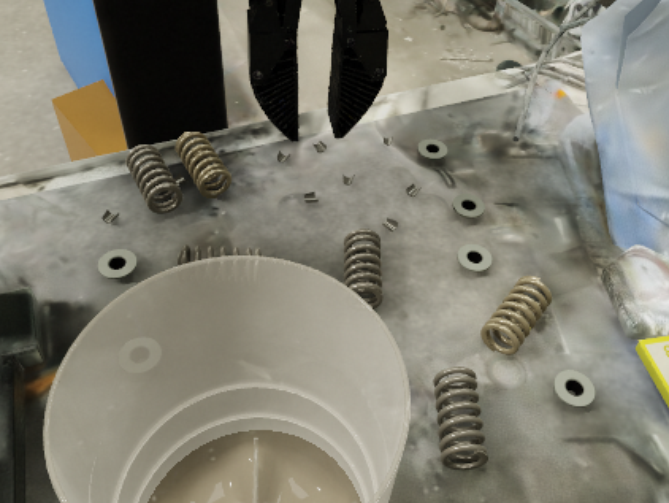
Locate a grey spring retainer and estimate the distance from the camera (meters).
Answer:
[124, 264], 0.448 meters

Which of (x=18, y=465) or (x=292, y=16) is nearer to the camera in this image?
(x=292, y=16)

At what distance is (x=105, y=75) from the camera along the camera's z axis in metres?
1.696

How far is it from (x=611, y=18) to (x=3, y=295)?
47.0 centimetres

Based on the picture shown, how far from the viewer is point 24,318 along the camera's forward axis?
0.401 m

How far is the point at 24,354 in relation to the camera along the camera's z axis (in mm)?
388

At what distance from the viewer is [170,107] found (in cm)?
92.1

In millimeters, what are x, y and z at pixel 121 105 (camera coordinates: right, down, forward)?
(-290, -199, 899)

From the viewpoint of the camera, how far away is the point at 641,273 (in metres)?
0.446

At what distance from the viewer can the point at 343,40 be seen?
1.115 ft

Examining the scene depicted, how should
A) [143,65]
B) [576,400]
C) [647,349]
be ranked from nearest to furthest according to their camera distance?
1. [576,400]
2. [647,349]
3. [143,65]

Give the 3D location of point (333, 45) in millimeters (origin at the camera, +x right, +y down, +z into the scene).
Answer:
(0, -116, 366)

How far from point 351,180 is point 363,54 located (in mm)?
176

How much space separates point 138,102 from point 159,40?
97 millimetres

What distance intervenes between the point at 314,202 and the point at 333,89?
0.439ft

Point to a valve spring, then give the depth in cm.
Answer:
(140, 181), 48.6 cm

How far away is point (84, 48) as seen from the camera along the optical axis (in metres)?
1.811

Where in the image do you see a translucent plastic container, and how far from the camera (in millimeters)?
(232, 497), 350 millimeters

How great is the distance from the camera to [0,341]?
0.389 meters

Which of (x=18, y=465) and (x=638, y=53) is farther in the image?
(x=638, y=53)
